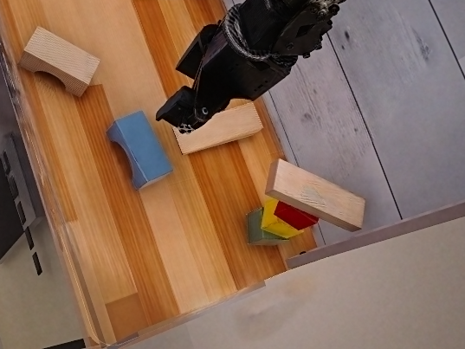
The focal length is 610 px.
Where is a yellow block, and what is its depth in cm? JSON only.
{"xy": [277, 225], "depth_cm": 53.8}
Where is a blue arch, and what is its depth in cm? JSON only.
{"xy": [139, 138], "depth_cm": 53.2}
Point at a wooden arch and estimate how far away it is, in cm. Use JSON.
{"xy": [51, 58], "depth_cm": 52.1}
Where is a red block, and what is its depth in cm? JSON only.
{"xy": [299, 219], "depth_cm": 52.0}
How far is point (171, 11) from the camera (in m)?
0.63
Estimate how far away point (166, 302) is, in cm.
52.4
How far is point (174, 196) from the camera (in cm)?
56.2
